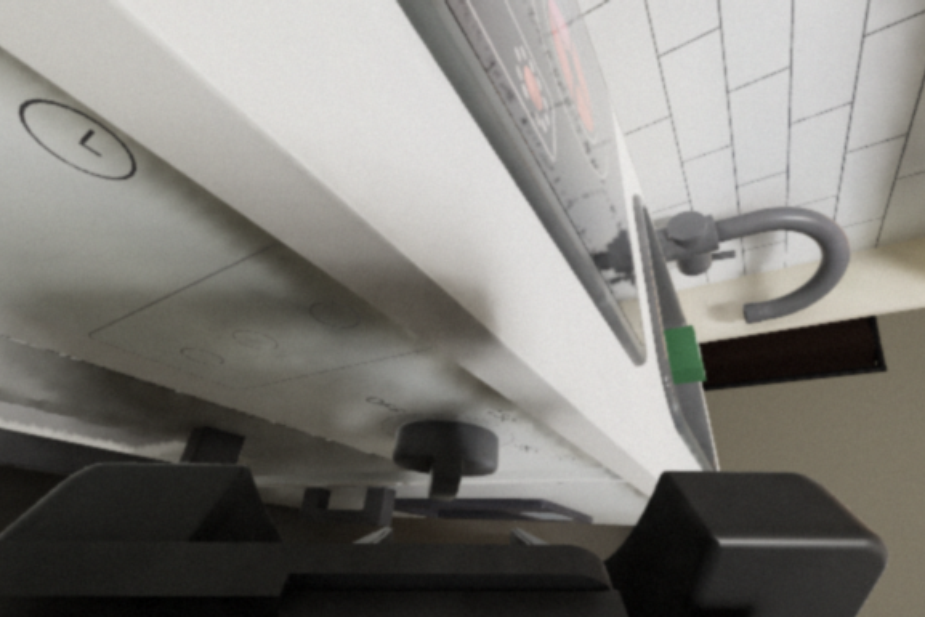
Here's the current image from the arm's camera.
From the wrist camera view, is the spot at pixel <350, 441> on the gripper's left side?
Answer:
Yes.
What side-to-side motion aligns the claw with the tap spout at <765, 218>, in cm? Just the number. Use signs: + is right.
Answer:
26.1
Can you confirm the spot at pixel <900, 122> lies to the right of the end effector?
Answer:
Yes.
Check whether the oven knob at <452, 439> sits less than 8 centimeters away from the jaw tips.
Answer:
Yes.
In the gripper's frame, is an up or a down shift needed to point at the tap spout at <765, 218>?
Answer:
up
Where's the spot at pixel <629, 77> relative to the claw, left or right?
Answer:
right
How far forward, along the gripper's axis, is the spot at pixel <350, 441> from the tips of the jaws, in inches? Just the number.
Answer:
1.8
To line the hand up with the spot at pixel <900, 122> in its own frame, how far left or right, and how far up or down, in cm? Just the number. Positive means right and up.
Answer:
32.8, 14.5
